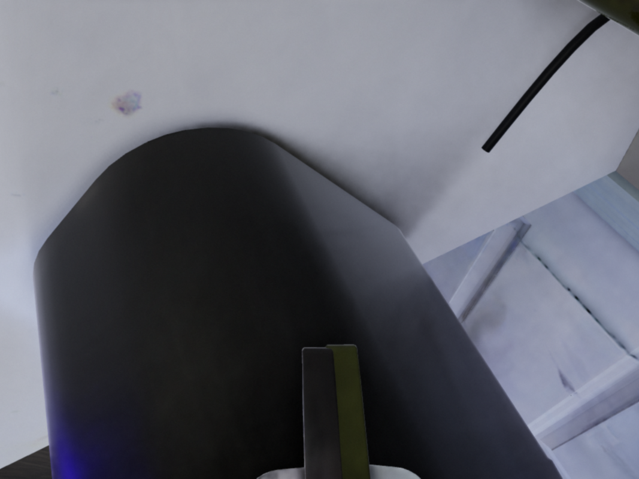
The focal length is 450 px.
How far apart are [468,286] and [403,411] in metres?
0.659

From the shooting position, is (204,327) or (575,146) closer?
(204,327)

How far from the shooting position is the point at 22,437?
34.3 centimetres

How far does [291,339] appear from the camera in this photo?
0.137m

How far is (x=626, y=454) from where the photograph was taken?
0.557 metres

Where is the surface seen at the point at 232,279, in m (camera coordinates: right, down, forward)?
(-0.029, 0.013, 0.147)

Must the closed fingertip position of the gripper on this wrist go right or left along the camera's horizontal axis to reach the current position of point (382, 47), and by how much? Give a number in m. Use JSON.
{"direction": "right", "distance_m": 0.027}

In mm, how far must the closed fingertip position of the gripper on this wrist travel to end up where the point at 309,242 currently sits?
68

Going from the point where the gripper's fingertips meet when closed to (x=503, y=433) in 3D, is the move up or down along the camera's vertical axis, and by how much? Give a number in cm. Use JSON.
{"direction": "down", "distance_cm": 5.3}

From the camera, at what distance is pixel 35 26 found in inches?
5.76

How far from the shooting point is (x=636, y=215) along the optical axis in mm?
442

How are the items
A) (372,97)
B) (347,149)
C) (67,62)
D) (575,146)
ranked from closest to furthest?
(67,62)
(372,97)
(347,149)
(575,146)

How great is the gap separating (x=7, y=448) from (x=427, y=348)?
34.9cm

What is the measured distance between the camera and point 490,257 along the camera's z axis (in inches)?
27.47

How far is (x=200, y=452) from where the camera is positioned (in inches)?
4.75

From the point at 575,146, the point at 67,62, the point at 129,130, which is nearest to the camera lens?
the point at 67,62

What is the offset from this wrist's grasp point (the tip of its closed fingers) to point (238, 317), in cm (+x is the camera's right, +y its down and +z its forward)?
(-2.7, -0.8, 2.7)

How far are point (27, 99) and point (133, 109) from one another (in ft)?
0.123

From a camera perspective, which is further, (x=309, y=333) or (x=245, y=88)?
(x=245, y=88)

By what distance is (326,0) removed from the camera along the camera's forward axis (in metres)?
0.183

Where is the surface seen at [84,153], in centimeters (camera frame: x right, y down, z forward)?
(-10.0, -3.6, 18.8)

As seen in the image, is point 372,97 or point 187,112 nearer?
point 187,112

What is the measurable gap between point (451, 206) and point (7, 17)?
291mm

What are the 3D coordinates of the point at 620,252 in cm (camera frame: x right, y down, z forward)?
(31.9, 1.4, 49.9)

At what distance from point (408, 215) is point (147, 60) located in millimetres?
214

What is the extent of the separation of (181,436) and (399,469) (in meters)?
0.067

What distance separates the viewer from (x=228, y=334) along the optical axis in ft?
0.447
